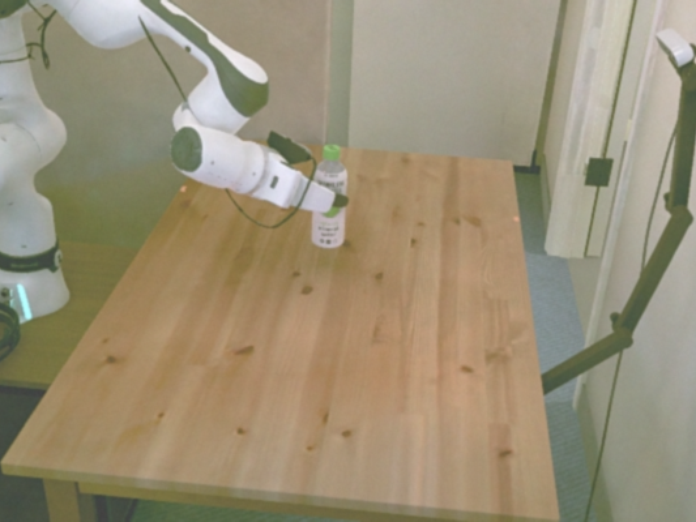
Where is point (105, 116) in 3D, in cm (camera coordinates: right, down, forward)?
(-60.6, -36.0, 220.8)

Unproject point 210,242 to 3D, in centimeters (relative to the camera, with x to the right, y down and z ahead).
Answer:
(-26.8, -3.7, 172.3)

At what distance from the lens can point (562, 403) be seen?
8.204 feet

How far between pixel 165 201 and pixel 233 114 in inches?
38.11

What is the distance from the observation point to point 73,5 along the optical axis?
1.386 metres

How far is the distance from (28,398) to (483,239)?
3.978 ft

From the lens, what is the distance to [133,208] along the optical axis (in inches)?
91.77

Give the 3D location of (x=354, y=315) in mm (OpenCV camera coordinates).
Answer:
(11, 94, 1517)

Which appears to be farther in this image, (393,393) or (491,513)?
(393,393)

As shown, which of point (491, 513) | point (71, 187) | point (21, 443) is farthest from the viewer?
point (71, 187)

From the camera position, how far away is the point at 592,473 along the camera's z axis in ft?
7.247

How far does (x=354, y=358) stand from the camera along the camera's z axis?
4.619ft

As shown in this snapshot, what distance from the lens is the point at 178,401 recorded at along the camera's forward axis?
1.299 meters

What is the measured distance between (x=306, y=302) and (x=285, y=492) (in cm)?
46.1

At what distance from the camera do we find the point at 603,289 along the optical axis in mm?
2274

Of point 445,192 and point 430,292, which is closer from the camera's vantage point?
point 430,292

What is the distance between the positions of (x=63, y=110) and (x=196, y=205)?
582 mm

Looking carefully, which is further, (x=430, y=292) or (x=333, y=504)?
(x=430, y=292)

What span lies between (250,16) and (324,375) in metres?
1.041

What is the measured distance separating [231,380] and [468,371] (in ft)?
1.216

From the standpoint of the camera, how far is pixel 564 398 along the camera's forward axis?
8.274 ft

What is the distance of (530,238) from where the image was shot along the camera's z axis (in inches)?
132.99

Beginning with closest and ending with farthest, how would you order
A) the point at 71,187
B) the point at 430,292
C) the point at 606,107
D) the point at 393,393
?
the point at 393,393
the point at 430,292
the point at 71,187
the point at 606,107
